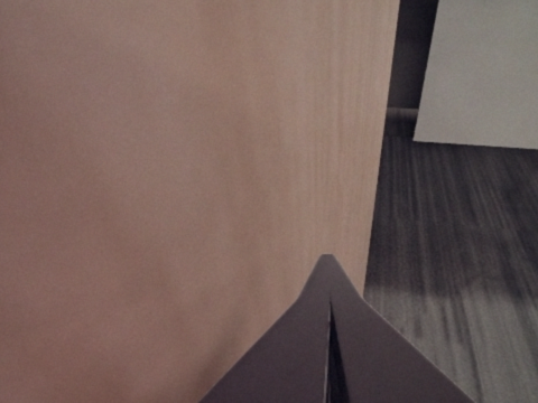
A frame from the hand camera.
Operator: If I wanted my jaws lined up with pixel <300, 189>, how far would I slide sideways, in cm? Spell it out.
Robot: One centimetre left.
Operator: to point at pixel <343, 0> how must the gripper move in left right and up down
(in cm) Spell it out.
Robot: One centimetre right; eight centimetres up.
Operator: left or right of the gripper, pixel <283, 266>?
Robot: Left.
Operator: How far to go forward till I'm level with pixel <300, 189>, in cm? Spell it out.
Robot: Five centimetres.
Operator: After going 5 centimetres forward, am I still short of pixel <343, 0>? Return a boolean.
Robot: True
Operator: If I'm looking through this camera, how far away is pixel <283, 266>, in cm? Spell it out.
Robot: Fifteen centimetres.
